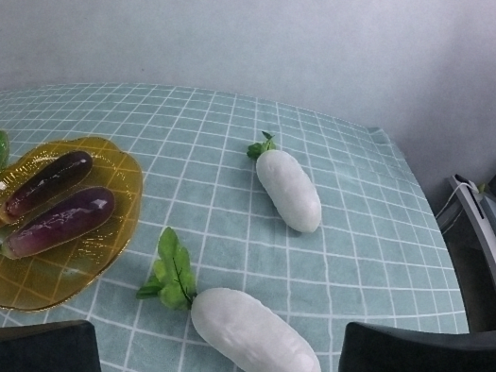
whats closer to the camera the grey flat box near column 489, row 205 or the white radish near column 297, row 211 the white radish
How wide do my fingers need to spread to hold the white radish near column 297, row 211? approximately 5.2 centimeters
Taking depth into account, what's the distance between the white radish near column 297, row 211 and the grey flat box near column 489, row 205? approximately 78.2 centimeters
